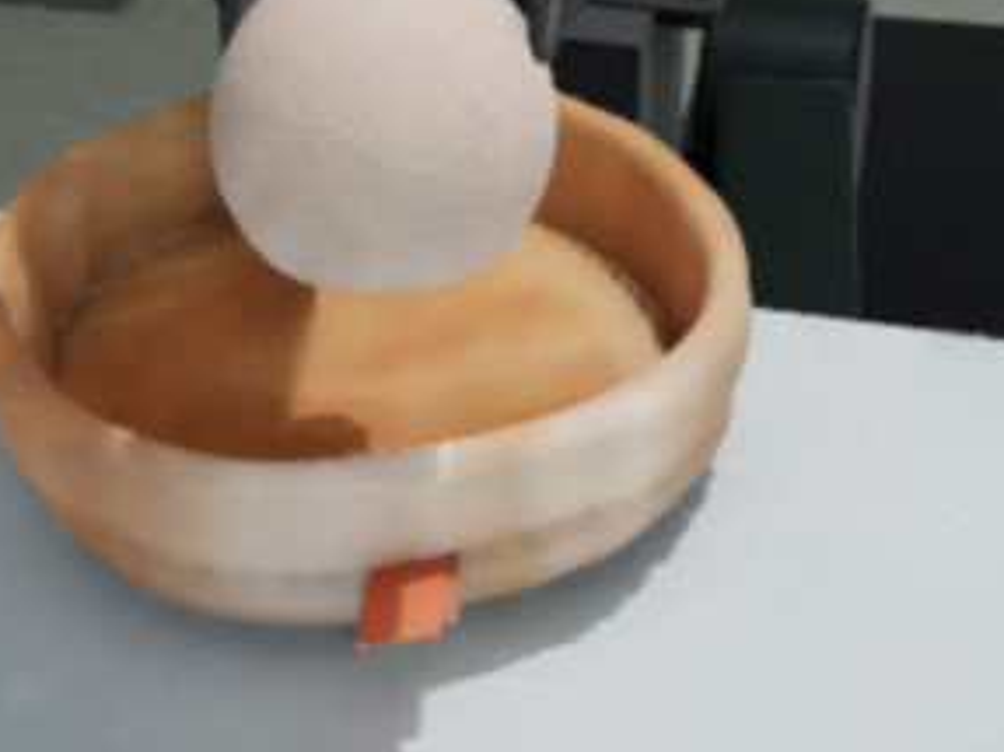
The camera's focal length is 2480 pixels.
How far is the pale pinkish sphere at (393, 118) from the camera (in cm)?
59.7
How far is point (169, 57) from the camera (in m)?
2.482
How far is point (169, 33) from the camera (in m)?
2.524
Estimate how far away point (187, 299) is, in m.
0.787
